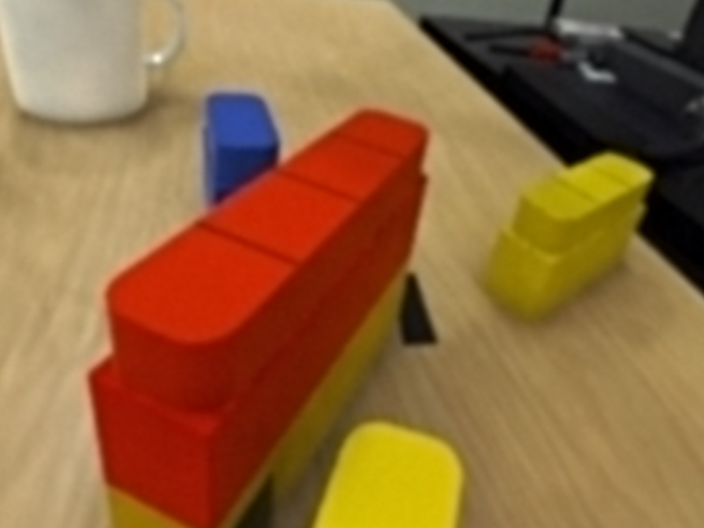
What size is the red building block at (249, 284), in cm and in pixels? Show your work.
Actual size ≈ 13.0 cm
Endpoints: (108, 486), (372, 109)
Size in the image = √((372 - 108)² + (486 - 109)²) = 460 px
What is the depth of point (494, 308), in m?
0.271
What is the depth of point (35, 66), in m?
0.324
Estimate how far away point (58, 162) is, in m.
0.308
